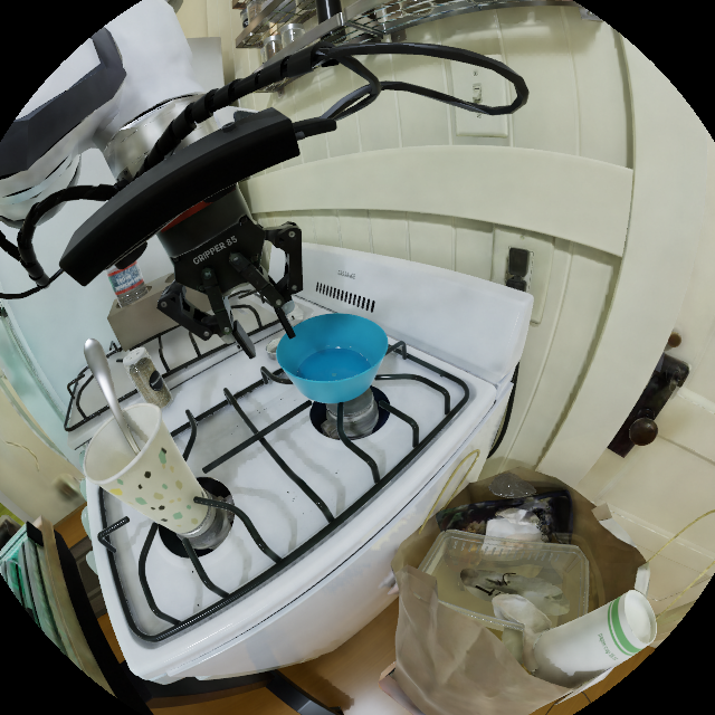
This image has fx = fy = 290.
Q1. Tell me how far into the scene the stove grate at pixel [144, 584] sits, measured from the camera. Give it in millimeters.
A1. 133 mm

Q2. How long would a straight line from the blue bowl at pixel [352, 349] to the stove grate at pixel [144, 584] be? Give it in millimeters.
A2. 346 mm

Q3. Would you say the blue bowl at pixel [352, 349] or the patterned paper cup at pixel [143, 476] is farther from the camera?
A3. the blue bowl

